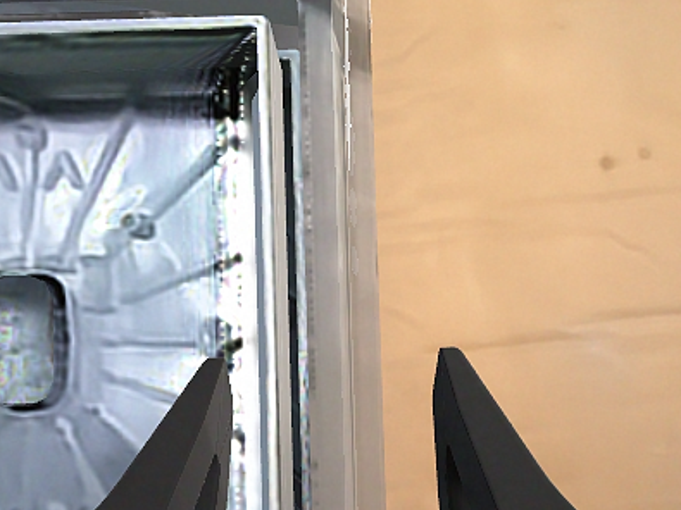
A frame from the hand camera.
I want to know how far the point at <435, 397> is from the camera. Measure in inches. 4.3
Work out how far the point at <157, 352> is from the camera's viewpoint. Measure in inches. 6.1
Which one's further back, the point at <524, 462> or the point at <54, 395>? point at <54, 395>
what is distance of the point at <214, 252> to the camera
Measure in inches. 6.1
